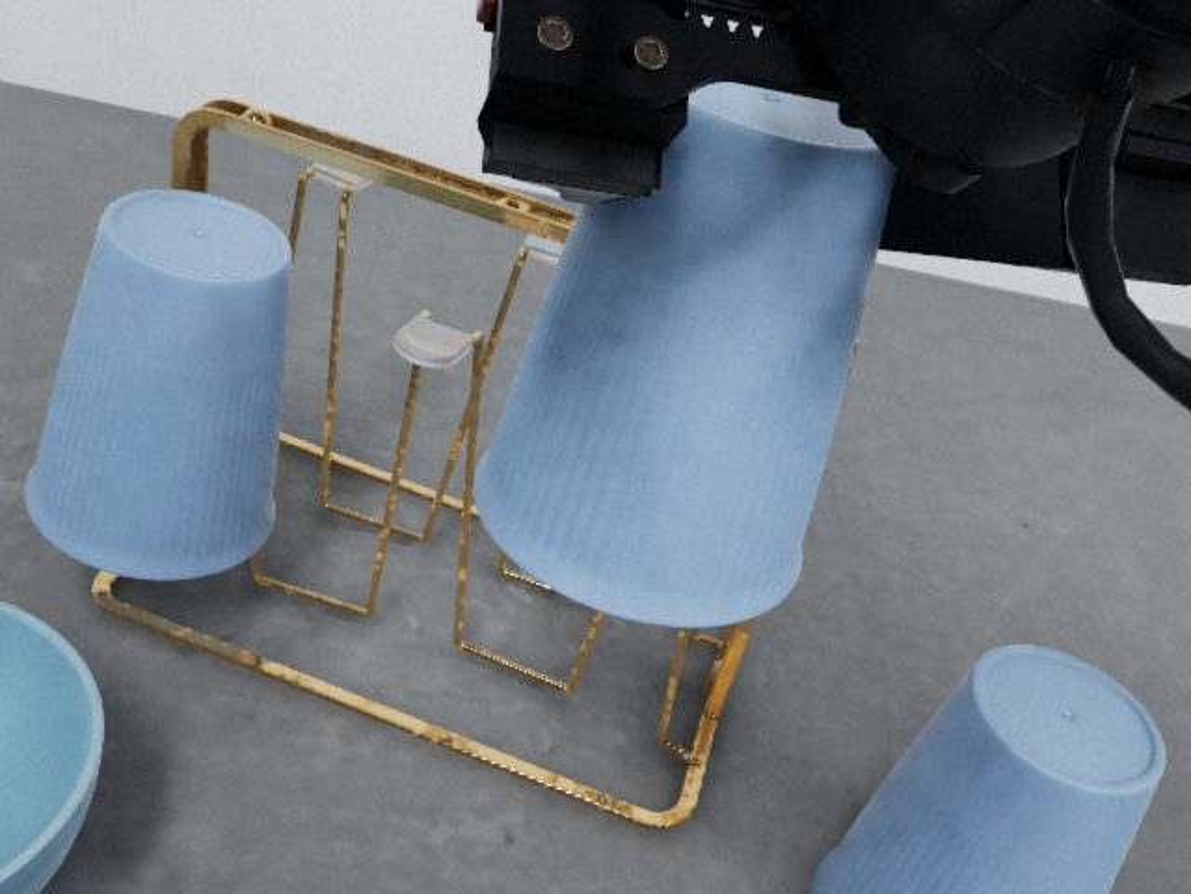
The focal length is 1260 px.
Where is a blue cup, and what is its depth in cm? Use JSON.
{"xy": [170, 284], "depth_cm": 36.6}
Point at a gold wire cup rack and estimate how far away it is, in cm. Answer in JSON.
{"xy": [432, 343], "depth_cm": 37.4}
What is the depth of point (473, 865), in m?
0.400
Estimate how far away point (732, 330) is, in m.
0.249
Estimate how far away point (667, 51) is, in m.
0.178
